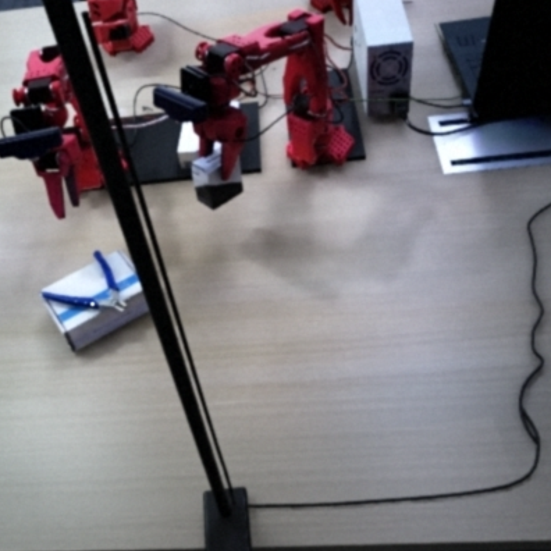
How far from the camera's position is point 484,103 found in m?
1.197

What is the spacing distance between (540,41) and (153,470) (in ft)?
2.772

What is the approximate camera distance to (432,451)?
0.804 metres

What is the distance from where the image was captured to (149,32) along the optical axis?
4.877 ft

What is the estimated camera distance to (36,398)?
2.949 ft

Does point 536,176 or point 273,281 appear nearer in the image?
point 273,281

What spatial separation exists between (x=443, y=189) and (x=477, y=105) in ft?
0.620

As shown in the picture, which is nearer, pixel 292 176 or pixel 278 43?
pixel 278 43

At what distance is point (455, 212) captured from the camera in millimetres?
1069

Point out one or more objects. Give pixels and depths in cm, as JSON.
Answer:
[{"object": "blue handled pliers", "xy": [56, 297], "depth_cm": 94.5}, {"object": "blue striped box", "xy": [91, 283], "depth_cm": 97.1}, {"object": "power supply", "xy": [381, 50], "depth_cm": 114.5}, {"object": "small box", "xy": [214, 194], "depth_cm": 99.1}]

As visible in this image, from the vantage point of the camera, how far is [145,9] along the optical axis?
1591 mm

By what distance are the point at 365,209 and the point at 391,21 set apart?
32.3cm

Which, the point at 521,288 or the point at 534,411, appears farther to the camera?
the point at 521,288

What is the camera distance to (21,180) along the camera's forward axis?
4.001 ft

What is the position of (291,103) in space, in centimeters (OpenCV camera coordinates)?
(2.3, -25.4, 108.0)

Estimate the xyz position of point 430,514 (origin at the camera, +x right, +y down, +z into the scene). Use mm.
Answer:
(168, 259, 753)

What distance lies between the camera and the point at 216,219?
1.106m

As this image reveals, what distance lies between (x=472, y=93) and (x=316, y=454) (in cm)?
70.5
